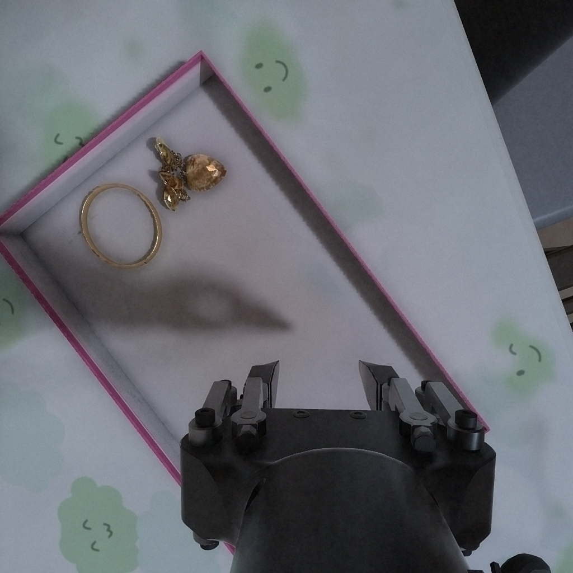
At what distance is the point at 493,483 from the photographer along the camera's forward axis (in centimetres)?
11.2

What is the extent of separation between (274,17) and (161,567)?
1.383 ft

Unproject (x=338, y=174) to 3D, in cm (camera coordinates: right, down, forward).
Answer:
(3.8, -8.1, 28.8)

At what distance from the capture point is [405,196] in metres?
0.286

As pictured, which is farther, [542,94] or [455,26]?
[542,94]

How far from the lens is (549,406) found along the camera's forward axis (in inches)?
11.29

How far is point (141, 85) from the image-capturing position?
29.2cm

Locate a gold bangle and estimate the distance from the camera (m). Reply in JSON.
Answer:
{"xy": [98, 253], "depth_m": 0.290}

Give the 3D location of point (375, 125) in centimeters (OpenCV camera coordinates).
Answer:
(6.4, -11.7, 28.5)

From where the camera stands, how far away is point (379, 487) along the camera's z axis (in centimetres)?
7.7

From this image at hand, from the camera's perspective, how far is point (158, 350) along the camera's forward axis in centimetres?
29.6

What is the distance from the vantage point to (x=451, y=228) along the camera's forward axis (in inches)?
11.24

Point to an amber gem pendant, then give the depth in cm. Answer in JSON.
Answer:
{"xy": [202, 176], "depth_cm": 27.8}

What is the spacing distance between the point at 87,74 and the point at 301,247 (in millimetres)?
205

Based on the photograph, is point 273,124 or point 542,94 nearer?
point 273,124

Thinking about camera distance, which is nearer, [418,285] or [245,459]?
[245,459]

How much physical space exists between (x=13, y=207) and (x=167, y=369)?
153mm

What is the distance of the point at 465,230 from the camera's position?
0.935 ft

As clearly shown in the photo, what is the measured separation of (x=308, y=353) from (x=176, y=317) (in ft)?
0.334
